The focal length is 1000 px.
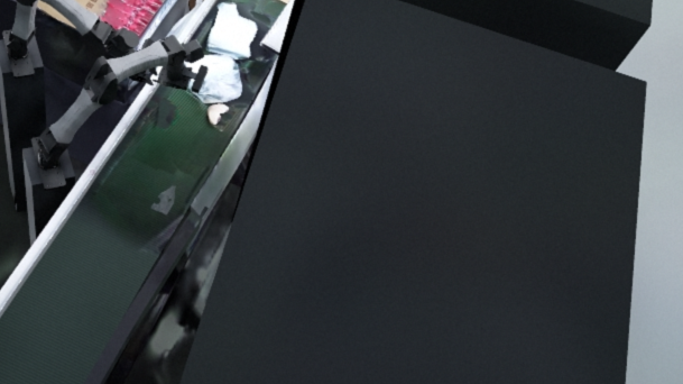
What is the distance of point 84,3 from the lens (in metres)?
3.88

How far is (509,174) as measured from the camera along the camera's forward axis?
228.0cm

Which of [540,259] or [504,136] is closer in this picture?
[540,259]

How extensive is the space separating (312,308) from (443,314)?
0.28 m

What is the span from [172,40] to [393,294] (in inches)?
54.79

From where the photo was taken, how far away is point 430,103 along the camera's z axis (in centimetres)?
232.8

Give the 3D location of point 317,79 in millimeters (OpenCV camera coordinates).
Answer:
(-54, -258, 2290)

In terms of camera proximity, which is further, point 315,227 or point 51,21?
point 51,21

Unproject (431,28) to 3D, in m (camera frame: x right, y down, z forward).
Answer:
(0.218, -0.397, 2.441)

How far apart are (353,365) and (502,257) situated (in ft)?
1.40

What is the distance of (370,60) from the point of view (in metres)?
2.35

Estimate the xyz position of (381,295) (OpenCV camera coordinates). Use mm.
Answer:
(82, 212, 2057)

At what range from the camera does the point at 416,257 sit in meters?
2.12

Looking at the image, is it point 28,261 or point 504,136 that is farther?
point 28,261

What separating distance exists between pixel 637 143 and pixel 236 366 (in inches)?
44.35

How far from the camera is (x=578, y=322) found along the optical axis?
213.1 cm

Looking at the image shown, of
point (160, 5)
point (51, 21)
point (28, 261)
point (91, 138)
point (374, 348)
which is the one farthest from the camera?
point (91, 138)

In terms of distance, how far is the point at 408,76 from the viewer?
235.3 cm

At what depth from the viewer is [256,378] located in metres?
1.91

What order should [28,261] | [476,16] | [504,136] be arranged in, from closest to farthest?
[504,136]
[476,16]
[28,261]

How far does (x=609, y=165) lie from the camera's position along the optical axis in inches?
92.79

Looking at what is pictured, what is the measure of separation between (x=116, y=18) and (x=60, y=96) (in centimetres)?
42.8

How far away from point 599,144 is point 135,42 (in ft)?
5.02
